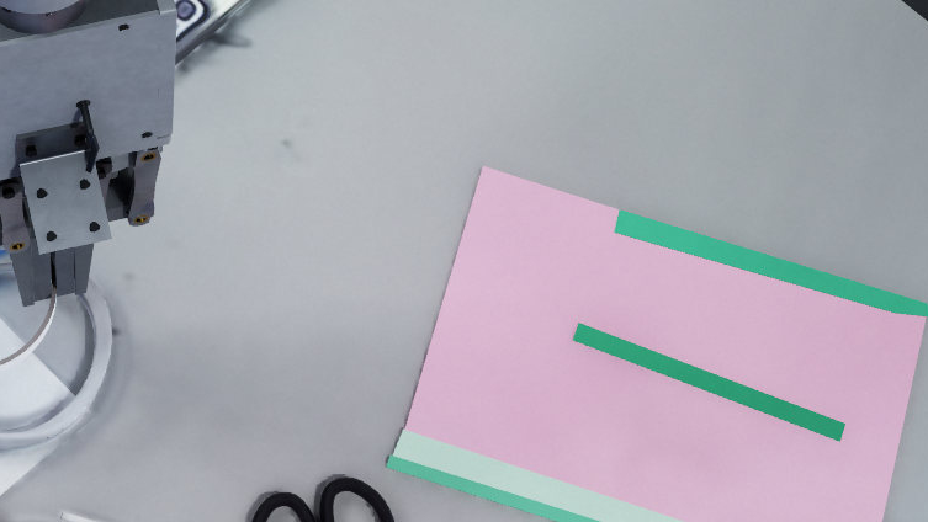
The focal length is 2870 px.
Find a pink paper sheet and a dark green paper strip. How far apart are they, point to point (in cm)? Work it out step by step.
Pink paper sheet: pixel (747, 312), depth ≈ 127.5 cm
Dark green paper strip: pixel (685, 369), depth ≈ 125.8 cm
Offset in the image plane ≈ 3.8 cm
Depth offset = 127.5 - 125.8 = 1.7 cm
Straight-line distance = √(offset in the image plane² + depth offset²) = √(3.8² + 1.7²) = 4.2 cm
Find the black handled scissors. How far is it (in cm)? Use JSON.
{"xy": [328, 504], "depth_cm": 120.9}
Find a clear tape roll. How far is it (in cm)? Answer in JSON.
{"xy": [97, 309], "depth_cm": 122.6}
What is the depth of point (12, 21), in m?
0.98
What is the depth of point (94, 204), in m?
1.05
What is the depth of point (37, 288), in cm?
116.2
